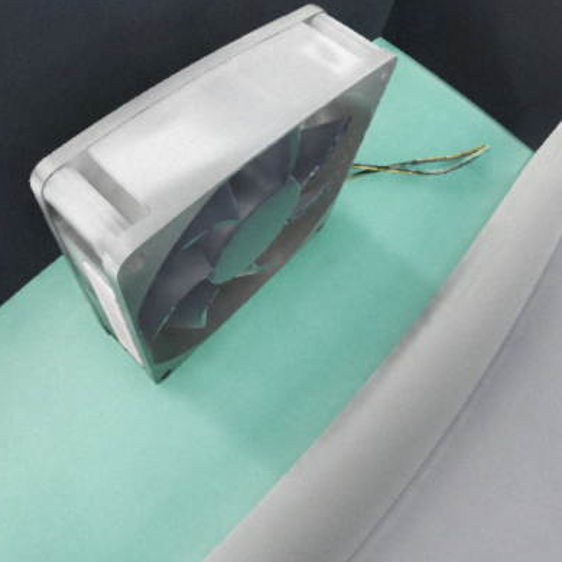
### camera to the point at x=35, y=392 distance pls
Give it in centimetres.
Approx. 13.3 centimeters

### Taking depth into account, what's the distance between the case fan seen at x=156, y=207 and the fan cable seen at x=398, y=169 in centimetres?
Approx. 13.3 centimeters

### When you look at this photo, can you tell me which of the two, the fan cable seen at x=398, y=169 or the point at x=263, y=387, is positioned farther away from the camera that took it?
The fan cable seen at x=398, y=169

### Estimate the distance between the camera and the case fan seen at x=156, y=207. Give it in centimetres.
Approx. 7.3 centimeters

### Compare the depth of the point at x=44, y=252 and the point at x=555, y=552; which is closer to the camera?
The point at x=555, y=552

